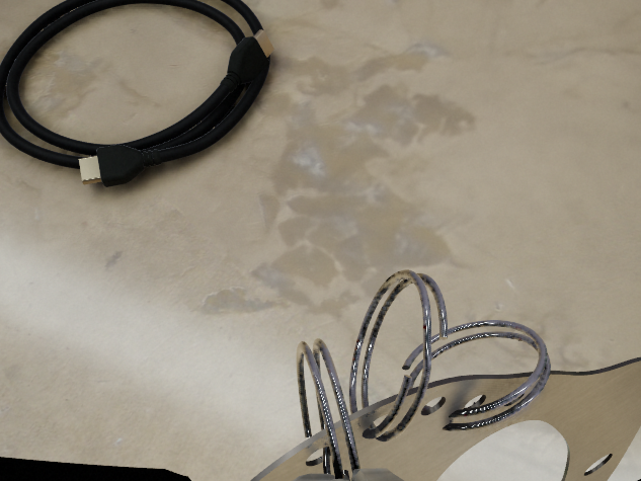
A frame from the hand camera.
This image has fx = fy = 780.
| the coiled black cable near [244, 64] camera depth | 42.0 cm. |
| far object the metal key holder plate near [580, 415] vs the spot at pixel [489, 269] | The spot at pixel [489, 269]. |
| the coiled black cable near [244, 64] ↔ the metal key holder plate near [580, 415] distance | 31.7 cm. |
